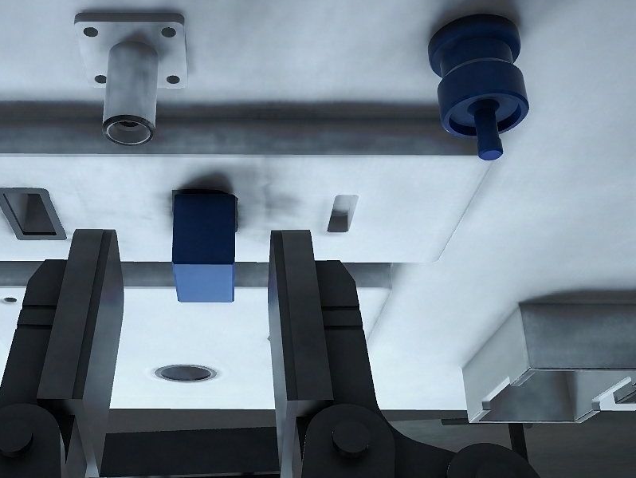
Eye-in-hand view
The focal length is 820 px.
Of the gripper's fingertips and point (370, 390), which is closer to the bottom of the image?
point (370, 390)
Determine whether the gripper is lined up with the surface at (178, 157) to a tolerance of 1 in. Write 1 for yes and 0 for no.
1
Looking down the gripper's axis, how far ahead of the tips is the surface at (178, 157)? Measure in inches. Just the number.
0.8
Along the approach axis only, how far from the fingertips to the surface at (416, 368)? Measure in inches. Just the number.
3.2
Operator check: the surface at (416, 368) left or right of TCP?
right
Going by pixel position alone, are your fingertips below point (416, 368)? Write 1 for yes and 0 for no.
0
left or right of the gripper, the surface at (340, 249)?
right
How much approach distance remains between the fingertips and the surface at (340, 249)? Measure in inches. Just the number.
1.3
